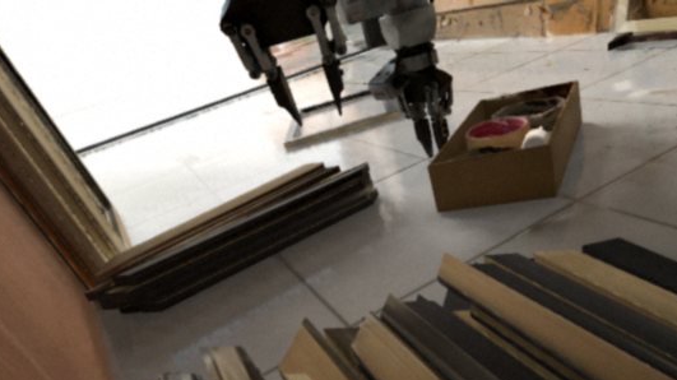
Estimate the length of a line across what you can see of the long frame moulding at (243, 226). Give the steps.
Actual size ≈ 34.2 cm
Opposite edges: (116, 284), (368, 171)
Size in pixels = √((368 − 116)² + (284 − 171)²) = 276 px
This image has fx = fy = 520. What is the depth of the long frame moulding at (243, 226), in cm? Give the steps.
Distance from the camera = focal length × actual size ÷ size in pixels = 520 × 34.2 ÷ 276 = 64.4 cm
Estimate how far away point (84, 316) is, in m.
0.578
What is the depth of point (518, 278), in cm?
40.1
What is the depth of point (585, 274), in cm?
41.1
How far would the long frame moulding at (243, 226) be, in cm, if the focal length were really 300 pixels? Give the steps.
Distance from the camera = focal length × actual size ÷ size in pixels = 300 × 34.2 ÷ 276 = 37.2 cm
